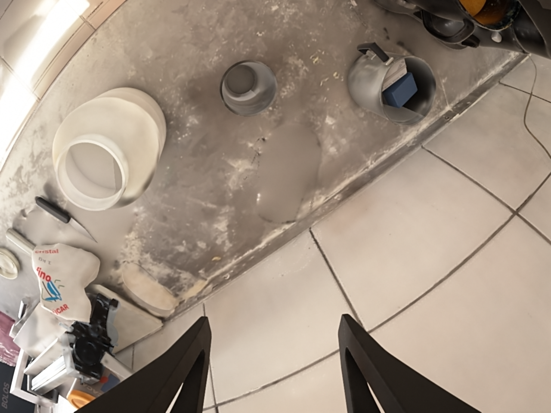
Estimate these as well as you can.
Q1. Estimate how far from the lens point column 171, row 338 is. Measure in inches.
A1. 25.1 inches

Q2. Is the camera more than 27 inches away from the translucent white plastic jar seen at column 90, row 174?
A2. No

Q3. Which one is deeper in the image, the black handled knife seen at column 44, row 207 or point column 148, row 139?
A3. The black handled knife seen at column 44, row 207

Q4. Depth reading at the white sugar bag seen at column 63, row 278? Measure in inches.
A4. 17.3 inches

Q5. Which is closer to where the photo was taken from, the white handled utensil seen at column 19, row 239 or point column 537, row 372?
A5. Point column 537, row 372

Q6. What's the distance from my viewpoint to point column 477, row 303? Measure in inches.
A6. 12.0 inches

